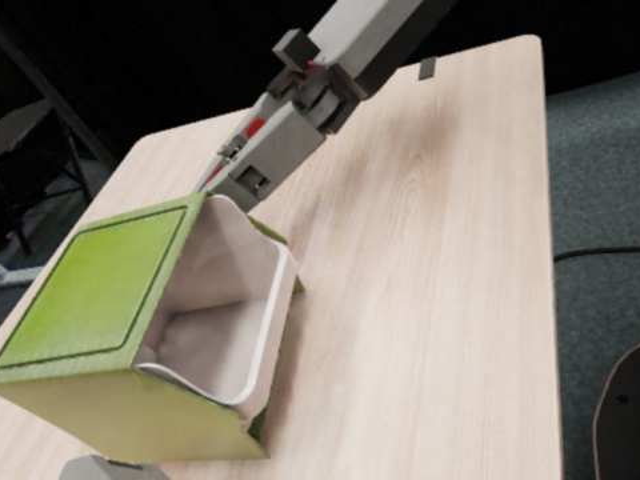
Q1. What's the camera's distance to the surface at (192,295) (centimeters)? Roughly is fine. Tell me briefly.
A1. The surface at (192,295) is at a depth of 47 cm.

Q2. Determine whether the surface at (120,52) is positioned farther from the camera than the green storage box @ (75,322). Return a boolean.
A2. true

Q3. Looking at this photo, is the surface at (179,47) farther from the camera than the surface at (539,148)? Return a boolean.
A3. true

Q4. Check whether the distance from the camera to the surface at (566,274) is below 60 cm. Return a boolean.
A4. false

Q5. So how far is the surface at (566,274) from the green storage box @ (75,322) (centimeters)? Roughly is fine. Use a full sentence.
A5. Measured point to point, the surface at (566,274) and the green storage box @ (75,322) are 98 cm apart.

